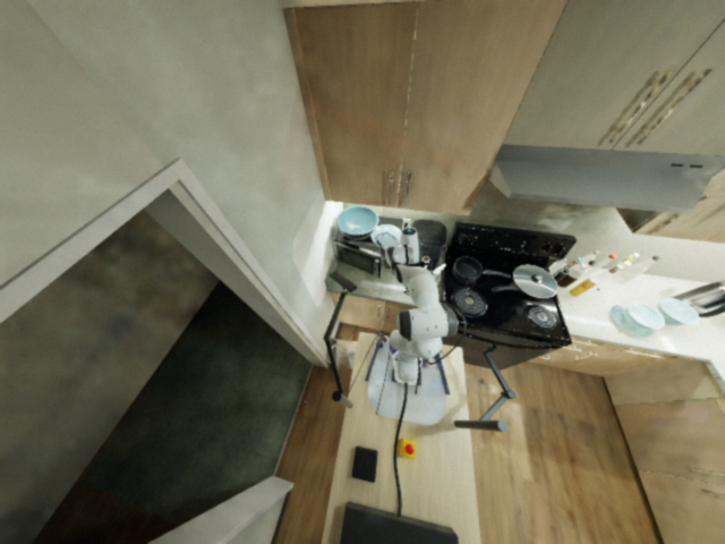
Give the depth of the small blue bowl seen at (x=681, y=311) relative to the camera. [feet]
4.5 ft
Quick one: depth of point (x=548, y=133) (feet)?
2.7 ft
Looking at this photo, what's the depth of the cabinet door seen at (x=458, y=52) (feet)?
2.3 ft
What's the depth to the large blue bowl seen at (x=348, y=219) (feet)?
5.3 ft
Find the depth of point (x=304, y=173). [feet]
3.4 ft
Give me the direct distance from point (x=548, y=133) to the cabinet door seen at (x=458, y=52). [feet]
1.5 ft
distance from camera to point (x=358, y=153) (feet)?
3.5 ft
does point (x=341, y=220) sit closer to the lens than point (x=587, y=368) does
yes
